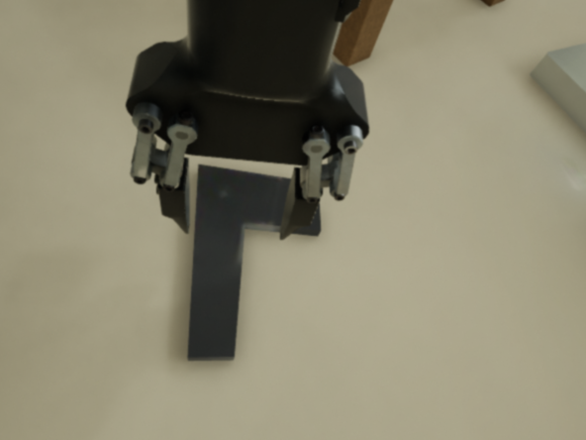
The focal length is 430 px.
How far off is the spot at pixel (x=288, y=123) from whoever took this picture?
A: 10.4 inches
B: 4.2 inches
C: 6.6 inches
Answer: C
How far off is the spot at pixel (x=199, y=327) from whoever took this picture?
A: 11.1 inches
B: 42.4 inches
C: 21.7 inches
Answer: A
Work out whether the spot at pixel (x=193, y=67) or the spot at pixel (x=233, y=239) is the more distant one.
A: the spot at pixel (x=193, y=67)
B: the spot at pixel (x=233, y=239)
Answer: B
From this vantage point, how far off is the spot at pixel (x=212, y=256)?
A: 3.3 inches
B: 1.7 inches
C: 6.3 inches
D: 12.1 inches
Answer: D
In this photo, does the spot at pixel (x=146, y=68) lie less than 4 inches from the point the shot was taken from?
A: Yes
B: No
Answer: B
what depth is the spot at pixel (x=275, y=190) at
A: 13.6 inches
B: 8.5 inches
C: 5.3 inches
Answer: A
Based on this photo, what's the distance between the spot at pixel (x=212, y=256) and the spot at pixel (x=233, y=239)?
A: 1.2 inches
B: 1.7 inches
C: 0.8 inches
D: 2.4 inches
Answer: C
